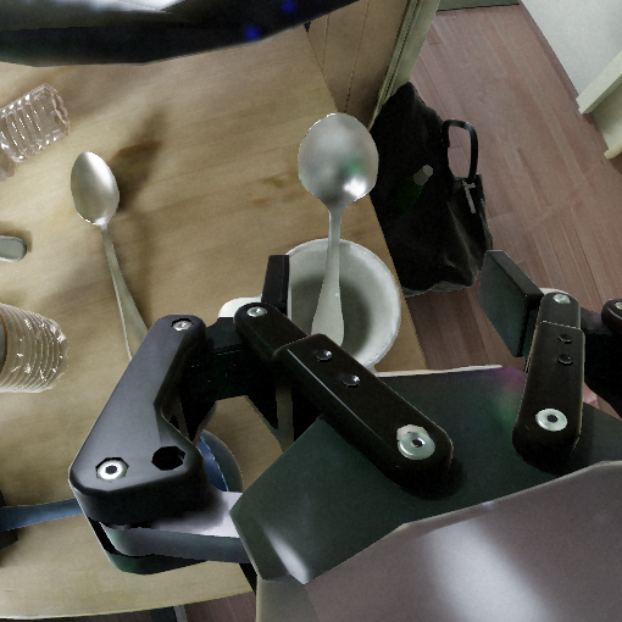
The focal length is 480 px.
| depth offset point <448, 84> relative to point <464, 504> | 136 centimeters |
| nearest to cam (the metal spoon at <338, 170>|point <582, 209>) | the metal spoon at <338, 170> |
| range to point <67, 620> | 114 centimeters |
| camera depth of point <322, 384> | 9 centimeters |
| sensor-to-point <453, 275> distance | 101 centimeters |
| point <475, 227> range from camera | 119 centimeters |
